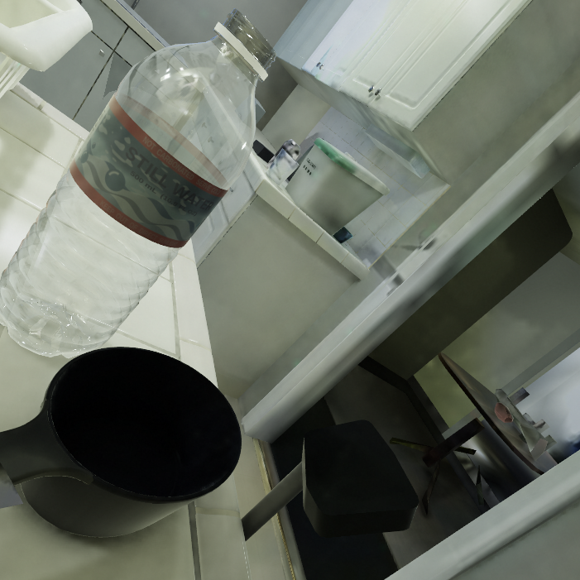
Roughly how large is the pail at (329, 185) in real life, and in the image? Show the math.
Physical size ≈ 29.2 cm
Endpoints: (302, 162), (360, 212)
Size in pixels = √((360 − 302)² + (212 − 162)²) = 77 px
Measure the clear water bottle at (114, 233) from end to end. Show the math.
Physical size ≈ 18.8 cm
Endpoints: (39, 354), (248, 19)
Size in pixels = √((248 − 39)² + (354 − 19)²) = 395 px
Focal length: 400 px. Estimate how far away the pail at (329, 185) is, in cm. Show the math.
Depth = focal length × physical size / size in pixels = 400 × 29.2 / 77 = 151.7 cm
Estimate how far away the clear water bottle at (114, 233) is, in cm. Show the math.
Depth = focal length × physical size / size in pixels = 400 × 18.8 / 395 = 19.0 cm
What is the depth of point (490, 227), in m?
1.52
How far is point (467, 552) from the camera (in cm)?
103.9
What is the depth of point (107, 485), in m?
0.14
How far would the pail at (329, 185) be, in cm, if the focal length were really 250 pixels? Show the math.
Depth = focal length × physical size / size in pixels = 250 × 29.2 / 77 = 94.8 cm
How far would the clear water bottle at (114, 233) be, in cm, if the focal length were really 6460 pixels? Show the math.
Depth = focal length × physical size / size in pixels = 6460 × 18.8 / 395 = 307.5 cm
